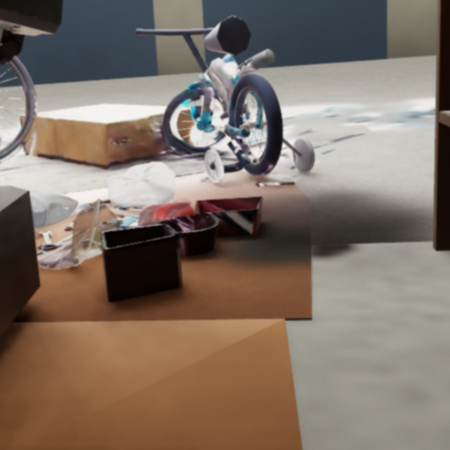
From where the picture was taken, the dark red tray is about 1.9 metres away.
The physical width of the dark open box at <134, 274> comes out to 0.2 metres.
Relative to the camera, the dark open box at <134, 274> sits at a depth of 1.5 metres.
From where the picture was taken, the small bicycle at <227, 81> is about 2.8 metres away.
